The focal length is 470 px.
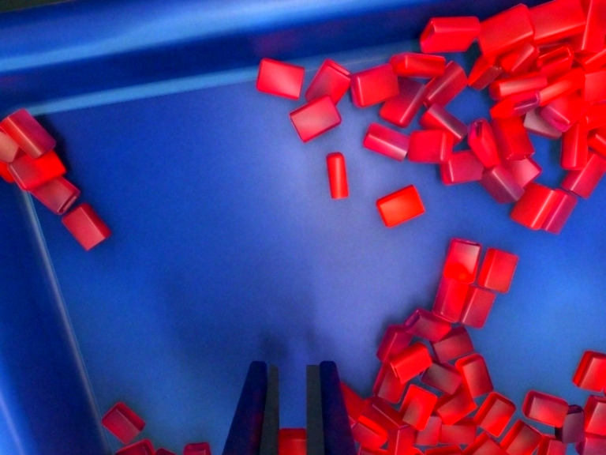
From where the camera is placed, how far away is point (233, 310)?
137mm

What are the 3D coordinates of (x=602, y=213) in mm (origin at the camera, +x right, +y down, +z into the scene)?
(82, -4, 129)

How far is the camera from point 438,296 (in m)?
0.130

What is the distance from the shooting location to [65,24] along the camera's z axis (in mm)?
96

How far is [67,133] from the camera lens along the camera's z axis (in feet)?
0.405

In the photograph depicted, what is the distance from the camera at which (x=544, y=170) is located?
0.125 meters

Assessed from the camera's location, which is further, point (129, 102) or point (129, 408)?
point (129, 408)

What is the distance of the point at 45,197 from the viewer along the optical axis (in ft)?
0.399

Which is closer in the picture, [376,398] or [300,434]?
[300,434]

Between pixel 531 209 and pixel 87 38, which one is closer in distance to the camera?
pixel 87 38

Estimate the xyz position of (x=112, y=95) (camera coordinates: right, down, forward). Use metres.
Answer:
(-0.049, -0.034, 0.120)

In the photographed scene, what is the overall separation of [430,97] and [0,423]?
139mm

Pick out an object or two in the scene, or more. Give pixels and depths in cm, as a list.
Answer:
- red sleeve [413,362]: 13.2 cm

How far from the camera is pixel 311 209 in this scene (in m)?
0.129

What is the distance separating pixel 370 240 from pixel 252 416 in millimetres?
60

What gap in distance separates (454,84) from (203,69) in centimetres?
6.2

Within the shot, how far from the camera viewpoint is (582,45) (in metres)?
0.102

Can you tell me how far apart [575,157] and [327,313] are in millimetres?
77
